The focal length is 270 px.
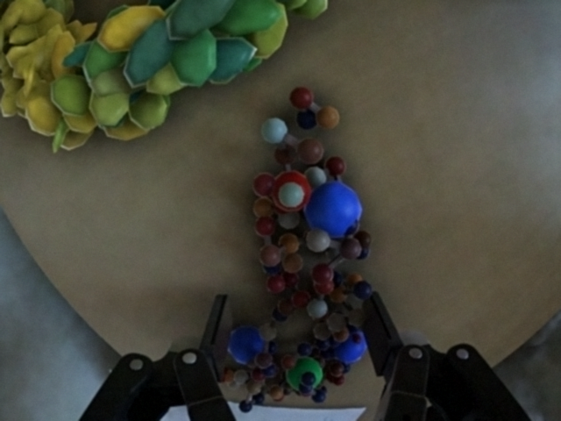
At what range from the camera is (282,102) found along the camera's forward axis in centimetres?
10.1

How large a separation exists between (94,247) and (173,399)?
0.09m

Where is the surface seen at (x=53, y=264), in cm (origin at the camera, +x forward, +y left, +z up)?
(12.8, 14.8, -3.5)

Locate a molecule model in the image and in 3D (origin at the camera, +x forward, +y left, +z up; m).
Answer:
(333, 213), at (0.092, -0.018, -0.001)

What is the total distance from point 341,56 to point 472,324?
0.620 ft

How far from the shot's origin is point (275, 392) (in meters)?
0.13

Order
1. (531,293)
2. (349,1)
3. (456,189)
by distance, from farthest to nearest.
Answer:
(531,293) → (456,189) → (349,1)

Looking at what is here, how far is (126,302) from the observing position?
13.5 cm

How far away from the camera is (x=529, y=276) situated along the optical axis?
13.5 cm

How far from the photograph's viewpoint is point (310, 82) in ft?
0.32

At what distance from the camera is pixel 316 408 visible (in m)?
0.17

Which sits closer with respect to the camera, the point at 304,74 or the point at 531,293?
the point at 304,74

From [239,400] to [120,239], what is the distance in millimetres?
146

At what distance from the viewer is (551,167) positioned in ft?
0.35

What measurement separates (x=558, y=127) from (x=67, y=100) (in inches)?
9.85

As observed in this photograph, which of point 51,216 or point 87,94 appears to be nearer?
point 87,94

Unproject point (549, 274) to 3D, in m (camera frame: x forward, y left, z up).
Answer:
(0.136, -0.219, -0.052)

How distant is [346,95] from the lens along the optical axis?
0.329 feet
